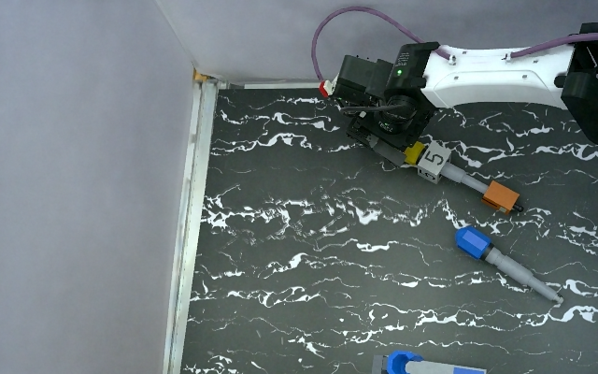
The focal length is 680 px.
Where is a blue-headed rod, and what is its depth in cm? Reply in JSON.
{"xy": [483, 249], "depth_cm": 104.1}
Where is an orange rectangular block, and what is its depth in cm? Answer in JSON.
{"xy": [503, 201], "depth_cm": 106.4}
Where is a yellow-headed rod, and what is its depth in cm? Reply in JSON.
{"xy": [460, 176], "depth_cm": 109.0}
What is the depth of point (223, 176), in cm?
120.7
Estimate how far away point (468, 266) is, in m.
1.07
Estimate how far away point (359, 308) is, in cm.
108.4
